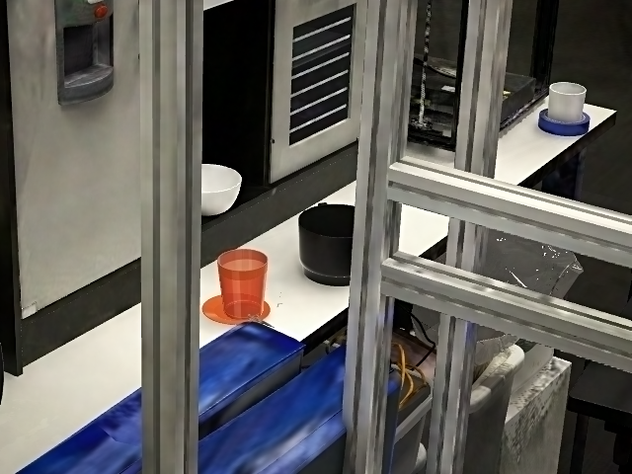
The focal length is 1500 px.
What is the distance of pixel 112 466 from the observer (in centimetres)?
160.1

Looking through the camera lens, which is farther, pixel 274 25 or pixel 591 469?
pixel 591 469

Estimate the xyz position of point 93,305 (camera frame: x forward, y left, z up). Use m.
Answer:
(2.157, 0.321, -0.099)

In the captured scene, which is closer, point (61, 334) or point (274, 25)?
point (61, 334)

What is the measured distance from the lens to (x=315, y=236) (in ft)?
7.500

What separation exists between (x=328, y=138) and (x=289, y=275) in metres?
0.331

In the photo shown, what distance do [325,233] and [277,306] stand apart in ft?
0.651

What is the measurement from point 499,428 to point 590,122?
0.642m

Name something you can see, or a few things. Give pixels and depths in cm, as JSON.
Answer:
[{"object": "cables", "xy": [400, 364], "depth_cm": 250.2}, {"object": "orange-red cup", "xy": [251, 268], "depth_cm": 223.3}]

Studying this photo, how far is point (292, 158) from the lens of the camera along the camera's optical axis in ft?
8.214

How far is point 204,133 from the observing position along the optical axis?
249.7 centimetres

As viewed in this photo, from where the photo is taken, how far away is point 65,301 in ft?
6.855

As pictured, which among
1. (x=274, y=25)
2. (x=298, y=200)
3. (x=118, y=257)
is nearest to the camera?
(x=118, y=257)

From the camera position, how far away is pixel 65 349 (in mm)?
2115

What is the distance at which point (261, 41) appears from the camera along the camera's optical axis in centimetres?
236.9

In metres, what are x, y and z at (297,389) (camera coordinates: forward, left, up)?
(1.749, 0.021, -0.178)

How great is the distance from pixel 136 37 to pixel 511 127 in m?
1.119

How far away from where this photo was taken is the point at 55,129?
6.465 ft
